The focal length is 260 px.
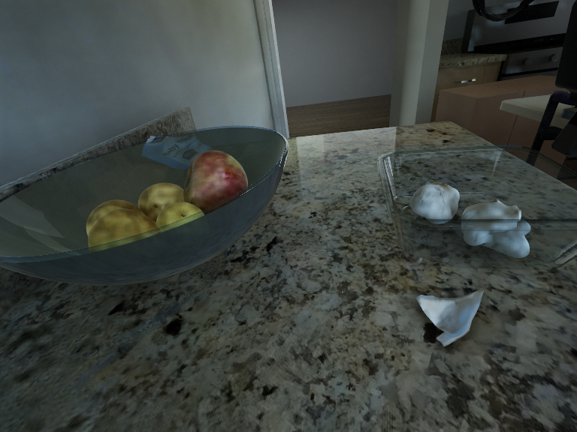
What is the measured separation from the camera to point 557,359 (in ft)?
0.53

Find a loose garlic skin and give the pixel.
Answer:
(453, 322)

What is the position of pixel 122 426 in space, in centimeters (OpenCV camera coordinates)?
(-10.4, 13.3, 16.3)

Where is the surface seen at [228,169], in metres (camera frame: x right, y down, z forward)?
(-0.067, -0.052, 0.292)

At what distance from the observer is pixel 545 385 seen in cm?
15.2

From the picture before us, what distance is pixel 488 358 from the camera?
0.17m

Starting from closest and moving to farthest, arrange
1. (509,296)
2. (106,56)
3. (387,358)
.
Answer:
(387,358), (509,296), (106,56)

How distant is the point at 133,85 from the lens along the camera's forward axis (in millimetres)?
499

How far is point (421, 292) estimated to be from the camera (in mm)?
218

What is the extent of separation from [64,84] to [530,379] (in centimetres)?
57.9

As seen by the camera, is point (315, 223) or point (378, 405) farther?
point (315, 223)

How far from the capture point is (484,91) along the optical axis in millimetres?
1319

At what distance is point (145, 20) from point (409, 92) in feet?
5.98

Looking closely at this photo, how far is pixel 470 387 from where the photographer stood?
0.16 metres

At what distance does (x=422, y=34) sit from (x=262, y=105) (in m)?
1.06

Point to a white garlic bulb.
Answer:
(443,201)

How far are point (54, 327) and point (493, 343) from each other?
361mm

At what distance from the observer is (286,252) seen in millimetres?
285

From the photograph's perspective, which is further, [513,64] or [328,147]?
[513,64]
